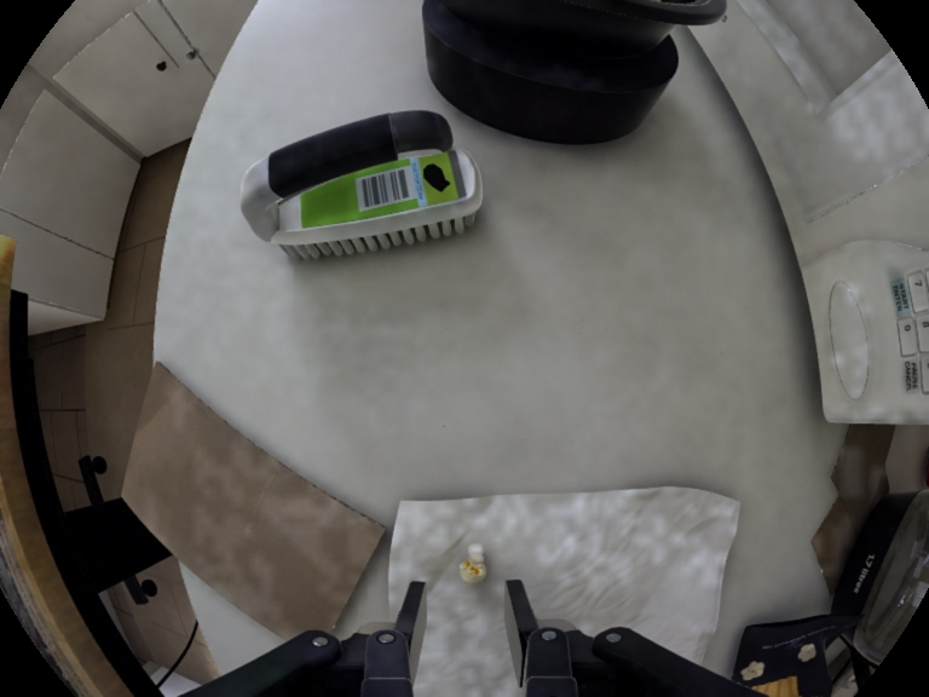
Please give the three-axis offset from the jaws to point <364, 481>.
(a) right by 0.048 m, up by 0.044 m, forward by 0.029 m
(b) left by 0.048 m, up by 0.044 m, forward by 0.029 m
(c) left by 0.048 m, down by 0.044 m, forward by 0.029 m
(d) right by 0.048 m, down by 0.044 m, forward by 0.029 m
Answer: (b)
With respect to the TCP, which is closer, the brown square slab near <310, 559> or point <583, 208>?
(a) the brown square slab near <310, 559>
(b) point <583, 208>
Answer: (a)
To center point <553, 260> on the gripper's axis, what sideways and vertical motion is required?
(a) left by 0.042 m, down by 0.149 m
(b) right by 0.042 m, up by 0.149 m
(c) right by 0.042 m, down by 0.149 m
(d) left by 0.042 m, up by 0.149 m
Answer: (b)
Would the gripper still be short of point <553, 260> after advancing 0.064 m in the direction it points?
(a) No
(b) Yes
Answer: (a)
